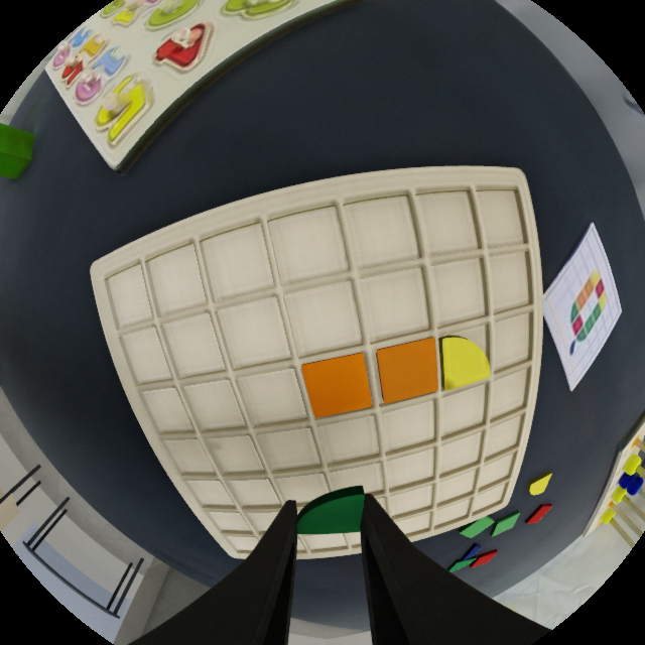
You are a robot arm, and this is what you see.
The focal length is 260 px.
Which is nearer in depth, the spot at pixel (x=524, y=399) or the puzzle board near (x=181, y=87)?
puzzle board near (x=181, y=87)
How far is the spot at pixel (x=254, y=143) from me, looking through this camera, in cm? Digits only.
9.3
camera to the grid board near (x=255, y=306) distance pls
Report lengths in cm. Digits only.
10.1
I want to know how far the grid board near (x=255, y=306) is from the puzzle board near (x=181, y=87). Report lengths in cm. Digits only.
11.5
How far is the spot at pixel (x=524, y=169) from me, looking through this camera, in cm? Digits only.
9.3
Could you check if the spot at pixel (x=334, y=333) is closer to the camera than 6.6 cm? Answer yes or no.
No.
